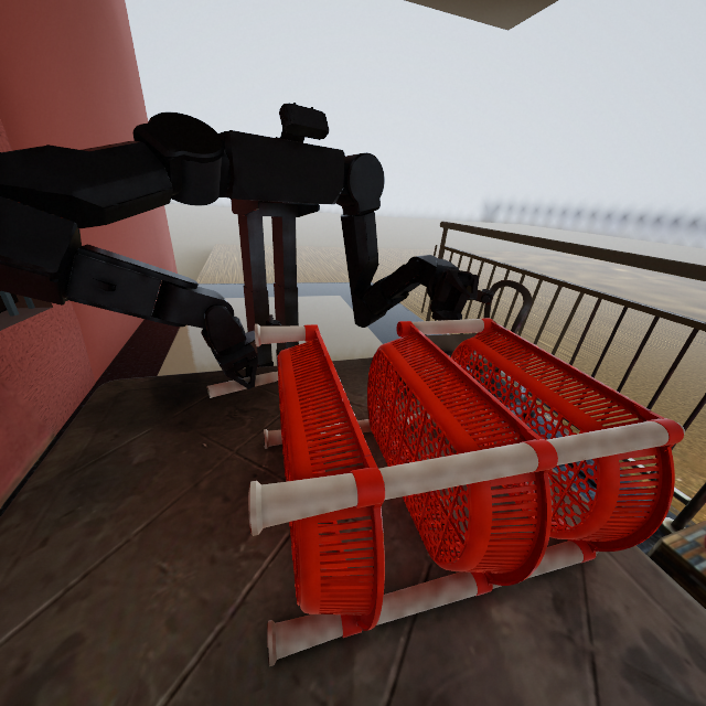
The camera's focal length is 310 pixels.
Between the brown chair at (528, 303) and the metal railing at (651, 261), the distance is 49.6 centimetres.
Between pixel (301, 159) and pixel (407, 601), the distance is 77.8 centimetres.
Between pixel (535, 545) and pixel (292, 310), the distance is 80.9 centimetres.
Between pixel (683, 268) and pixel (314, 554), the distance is 154.3 centimetres.
